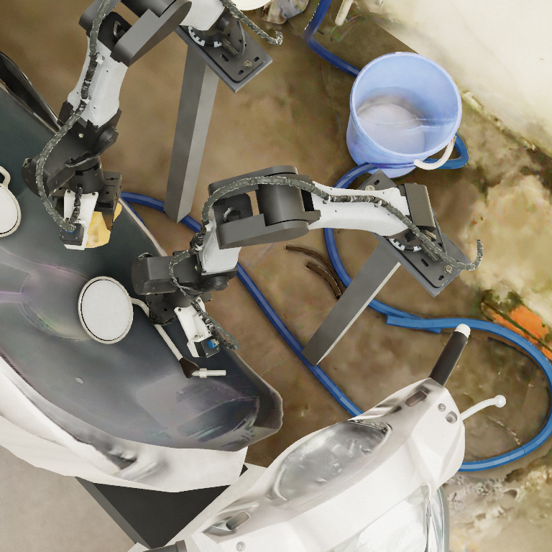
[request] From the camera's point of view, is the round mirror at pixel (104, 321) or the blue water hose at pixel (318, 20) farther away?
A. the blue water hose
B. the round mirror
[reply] A
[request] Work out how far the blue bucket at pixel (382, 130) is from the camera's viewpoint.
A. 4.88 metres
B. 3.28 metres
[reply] B
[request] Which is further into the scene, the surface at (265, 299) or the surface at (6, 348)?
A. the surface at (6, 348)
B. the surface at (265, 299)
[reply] B
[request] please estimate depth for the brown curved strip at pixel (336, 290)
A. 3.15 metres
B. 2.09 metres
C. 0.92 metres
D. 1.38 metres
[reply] A
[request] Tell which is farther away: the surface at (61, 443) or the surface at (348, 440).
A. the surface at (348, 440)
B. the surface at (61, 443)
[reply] B
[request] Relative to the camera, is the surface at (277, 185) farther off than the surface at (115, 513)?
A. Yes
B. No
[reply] B
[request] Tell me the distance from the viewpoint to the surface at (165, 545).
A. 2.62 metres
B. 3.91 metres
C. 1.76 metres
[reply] A
